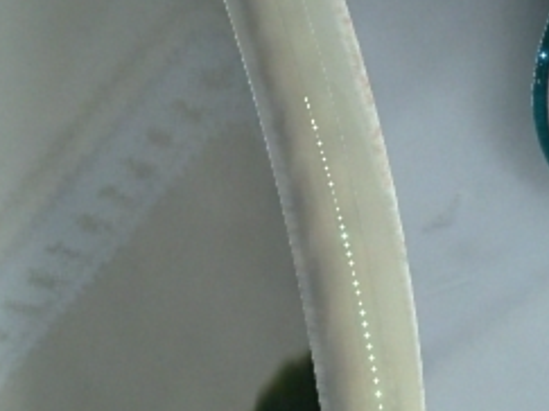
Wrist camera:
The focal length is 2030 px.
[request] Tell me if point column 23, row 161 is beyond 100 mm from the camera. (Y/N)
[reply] Y
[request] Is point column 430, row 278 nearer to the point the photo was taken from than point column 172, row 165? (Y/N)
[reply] N
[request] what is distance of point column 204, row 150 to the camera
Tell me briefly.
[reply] 147 mm from the camera.
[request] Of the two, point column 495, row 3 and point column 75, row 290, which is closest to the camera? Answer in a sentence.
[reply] I'd say point column 75, row 290.
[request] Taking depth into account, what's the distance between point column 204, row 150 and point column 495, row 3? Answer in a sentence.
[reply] I get 370 mm.
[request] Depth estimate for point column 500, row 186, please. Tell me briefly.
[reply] Depth: 567 mm.
